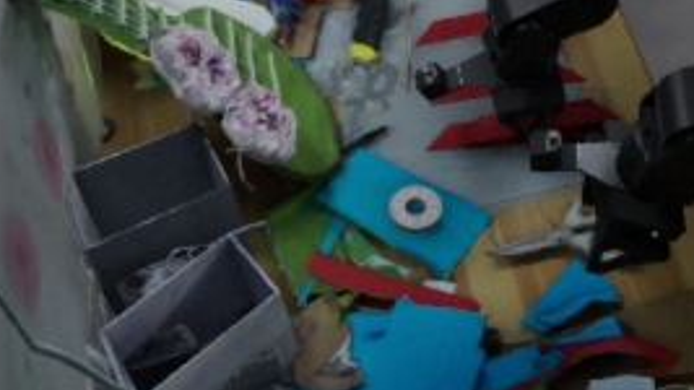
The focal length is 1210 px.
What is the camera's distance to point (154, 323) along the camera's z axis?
3.572ft

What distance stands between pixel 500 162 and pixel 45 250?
481 mm

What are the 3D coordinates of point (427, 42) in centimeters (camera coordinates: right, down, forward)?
(9.1, -17.1, 135.0)

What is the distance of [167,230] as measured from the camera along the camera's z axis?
44.03 inches

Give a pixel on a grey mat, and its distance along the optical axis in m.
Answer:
(370, 87), 1.326 m

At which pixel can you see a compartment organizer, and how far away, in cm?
(149, 204), 122.1 cm

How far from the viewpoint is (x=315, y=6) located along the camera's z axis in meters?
1.40

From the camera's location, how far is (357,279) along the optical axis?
1.17m

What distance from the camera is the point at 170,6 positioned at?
1391 millimetres

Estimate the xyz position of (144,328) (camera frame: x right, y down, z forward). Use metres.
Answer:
(-0.180, 0.119, 1.082)

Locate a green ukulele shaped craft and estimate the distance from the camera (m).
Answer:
(224,68), 1.129 m

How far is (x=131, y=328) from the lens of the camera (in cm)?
106.8

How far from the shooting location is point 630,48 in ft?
4.32

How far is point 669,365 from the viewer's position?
42.64 inches
